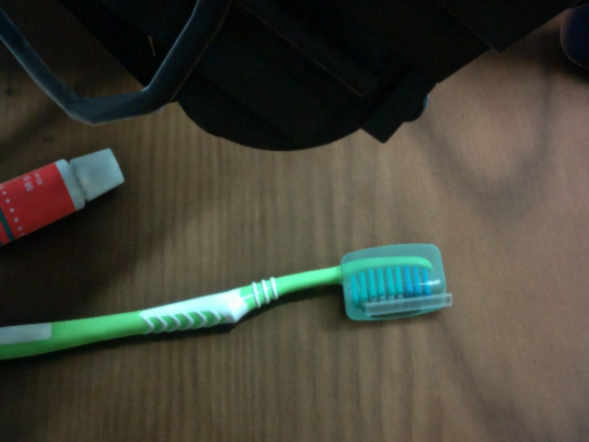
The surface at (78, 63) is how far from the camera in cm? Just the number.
52.1
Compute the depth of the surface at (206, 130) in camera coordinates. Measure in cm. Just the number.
24.0
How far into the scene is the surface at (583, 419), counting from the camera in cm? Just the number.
38.1
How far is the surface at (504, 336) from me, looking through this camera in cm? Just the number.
40.5
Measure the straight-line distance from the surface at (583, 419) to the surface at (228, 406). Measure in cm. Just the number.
12.0
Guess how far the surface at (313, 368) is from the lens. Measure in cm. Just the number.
40.4
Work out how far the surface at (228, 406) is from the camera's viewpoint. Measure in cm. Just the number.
39.7
